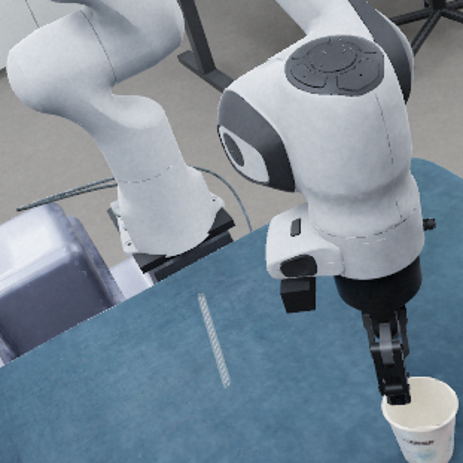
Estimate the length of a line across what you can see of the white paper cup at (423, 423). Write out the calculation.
Physical span ≈ 7.0 cm
Edges: (396, 437), (458, 406)
Span in the image = √((458 − 396)² + (437 − 406)²) = 69 px
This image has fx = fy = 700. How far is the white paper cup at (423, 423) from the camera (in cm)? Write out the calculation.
Depth = focal length × physical span / span in the image = 700 × 7.0 / 69 = 71.0 cm
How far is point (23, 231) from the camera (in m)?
1.280
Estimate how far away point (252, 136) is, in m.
0.548
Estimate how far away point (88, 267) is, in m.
1.233
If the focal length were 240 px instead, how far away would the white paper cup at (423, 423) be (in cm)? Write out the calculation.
Depth = focal length × physical span / span in the image = 240 × 7.0 / 69 = 24.3 cm
